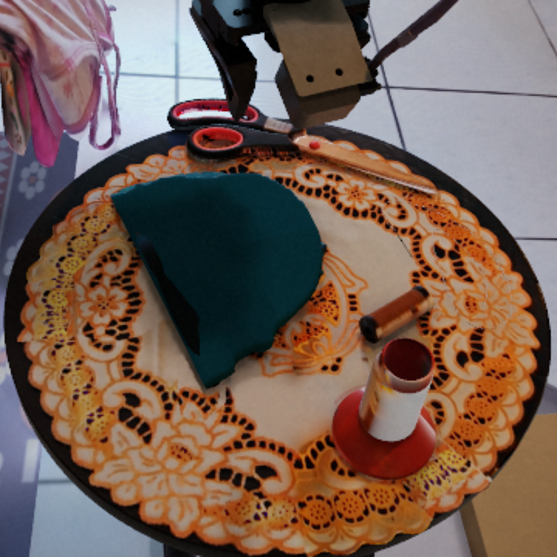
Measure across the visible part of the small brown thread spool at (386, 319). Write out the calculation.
True size ≈ 6.4 cm
Edges: (360, 335), (431, 294)
Apparent size = √((431 - 360)² + (335 - 294)²) = 82 px
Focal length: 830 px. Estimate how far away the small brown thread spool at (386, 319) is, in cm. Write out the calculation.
Distance = focal length · true size / apparent size = 830 · 6.4 / 82 = 64.8 cm
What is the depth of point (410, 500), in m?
0.560
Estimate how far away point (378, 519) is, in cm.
54.9
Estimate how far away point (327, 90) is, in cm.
50.7
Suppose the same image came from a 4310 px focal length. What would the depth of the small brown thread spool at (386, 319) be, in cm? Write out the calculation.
Distance = focal length · true size / apparent size = 4310 · 6.4 / 82 = 336.4 cm
